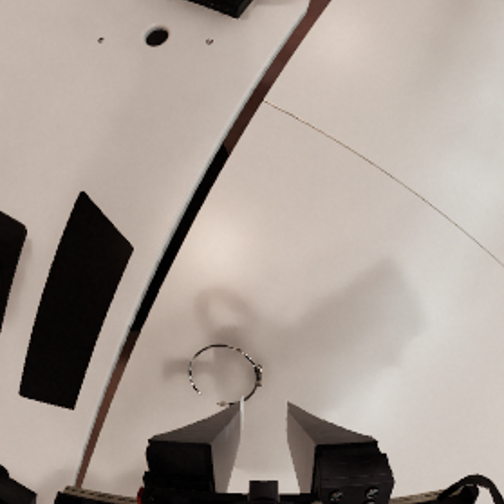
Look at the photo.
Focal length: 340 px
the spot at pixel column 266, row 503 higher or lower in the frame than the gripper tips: lower
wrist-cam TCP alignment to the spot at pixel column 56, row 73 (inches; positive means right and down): (-6.5, -9.3)
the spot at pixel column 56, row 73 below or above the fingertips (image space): above
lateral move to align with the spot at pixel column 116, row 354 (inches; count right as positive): -4.7
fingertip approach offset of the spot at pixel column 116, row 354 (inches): 2.6
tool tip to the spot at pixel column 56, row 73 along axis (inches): 2.5
